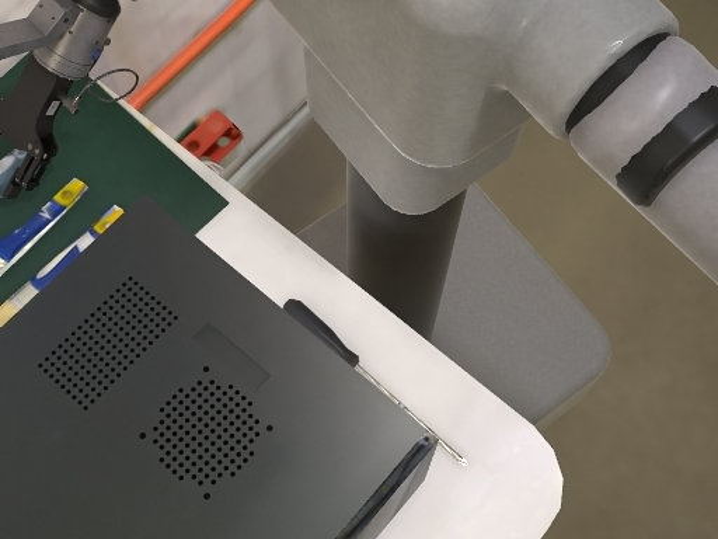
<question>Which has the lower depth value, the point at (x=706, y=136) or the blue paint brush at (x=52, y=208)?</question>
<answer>The point at (x=706, y=136)</answer>
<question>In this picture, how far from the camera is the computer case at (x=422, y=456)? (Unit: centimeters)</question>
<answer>78.6cm</answer>
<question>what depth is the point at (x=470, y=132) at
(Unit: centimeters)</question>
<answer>67.7cm</answer>
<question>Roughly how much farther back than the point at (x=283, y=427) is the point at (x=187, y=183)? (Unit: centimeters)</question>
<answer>28.3cm</answer>
